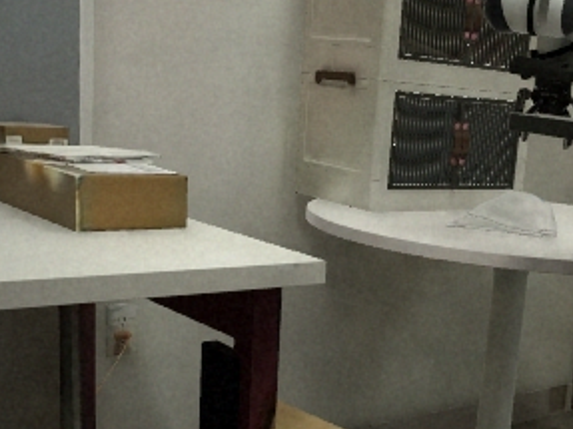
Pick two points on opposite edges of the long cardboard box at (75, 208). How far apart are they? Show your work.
Real size ≈ 9.2 cm
Edges: (72, 231), (81, 169)
Size in pixels = √((81 − 72)² + (231 − 169)²) = 63 px
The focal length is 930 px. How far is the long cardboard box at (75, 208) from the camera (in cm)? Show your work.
Depth = focal length × real size ÷ size in pixels = 930 × 9.2 ÷ 63 = 135.8 cm
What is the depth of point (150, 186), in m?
1.430
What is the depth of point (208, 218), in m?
2.088
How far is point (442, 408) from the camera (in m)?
2.742
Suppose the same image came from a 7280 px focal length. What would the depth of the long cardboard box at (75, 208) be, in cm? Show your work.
Depth = focal length × real size ÷ size in pixels = 7280 × 9.2 ÷ 63 = 1063.1 cm
